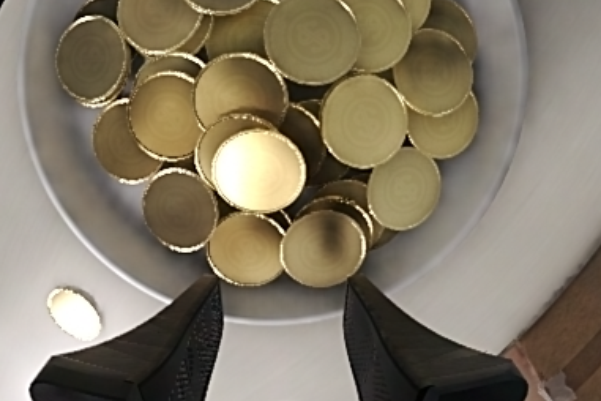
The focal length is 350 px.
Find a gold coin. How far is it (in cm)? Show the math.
Pixel: (306, 253)
Opposite edges: (280, 248), (365, 248)
Size in pixels = 365 − 280 = 85 px
Physical size ≈ 3.3 cm
Distance from the camera = focal length × physical size / size in pixels = 350 × 3.3 / 85 = 13.6 cm
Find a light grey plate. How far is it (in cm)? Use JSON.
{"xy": [55, 131], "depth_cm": 12.2}
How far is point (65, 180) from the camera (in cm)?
12.4
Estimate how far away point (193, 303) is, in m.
0.09
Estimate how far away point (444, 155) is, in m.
0.13
